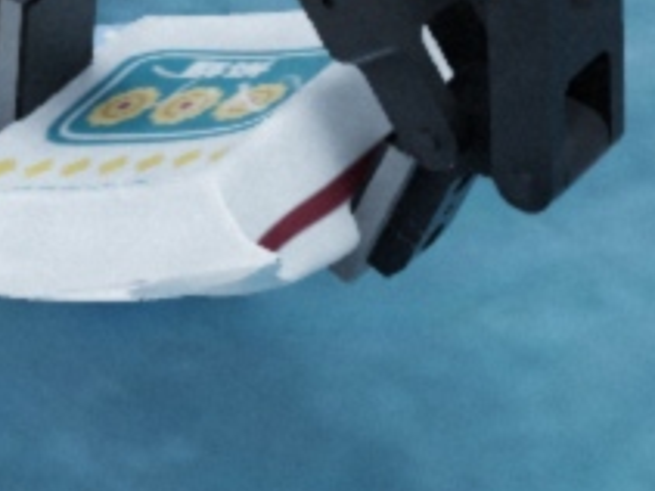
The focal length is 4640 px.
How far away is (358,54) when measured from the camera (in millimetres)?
789

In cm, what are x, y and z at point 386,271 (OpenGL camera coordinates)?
(1.0, -0.5, -82.5)

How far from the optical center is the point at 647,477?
87.3cm

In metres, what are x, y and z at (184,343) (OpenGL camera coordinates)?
(-0.028, -0.019, -0.913)

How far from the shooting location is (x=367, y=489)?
873mm

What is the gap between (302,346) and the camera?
911mm

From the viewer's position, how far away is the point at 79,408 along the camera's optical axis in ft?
2.944

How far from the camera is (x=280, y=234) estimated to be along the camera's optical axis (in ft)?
2.633

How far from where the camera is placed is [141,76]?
86.1 cm

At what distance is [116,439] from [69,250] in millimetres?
88

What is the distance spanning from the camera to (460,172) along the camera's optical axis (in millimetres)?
802

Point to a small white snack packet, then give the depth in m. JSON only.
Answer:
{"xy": [175, 200], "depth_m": 0.795}

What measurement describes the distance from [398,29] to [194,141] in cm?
5.3
